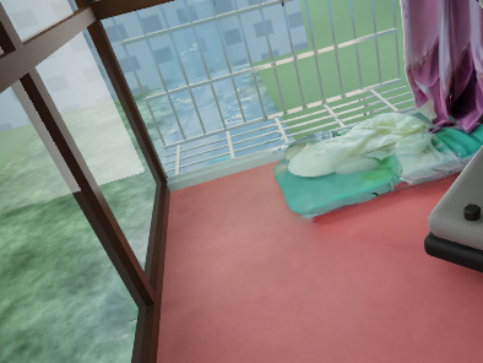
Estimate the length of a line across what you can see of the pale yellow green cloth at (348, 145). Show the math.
Actual span ≈ 59.9 cm
Endpoints: (289, 171), (415, 117)
Span in the image = √((415 − 289)² + (171 − 117)²) = 137 px
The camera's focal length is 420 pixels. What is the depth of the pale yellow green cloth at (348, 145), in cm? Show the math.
Depth = focal length × actual span ÷ span in the image = 420 × 59.9 ÷ 137 = 183.6 cm
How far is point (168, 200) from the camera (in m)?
1.894
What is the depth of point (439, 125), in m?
1.813
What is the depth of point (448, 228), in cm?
111.2
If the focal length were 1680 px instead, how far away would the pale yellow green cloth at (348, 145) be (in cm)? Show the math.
Depth = focal length × actual span ÷ span in the image = 1680 × 59.9 ÷ 137 = 734.5 cm
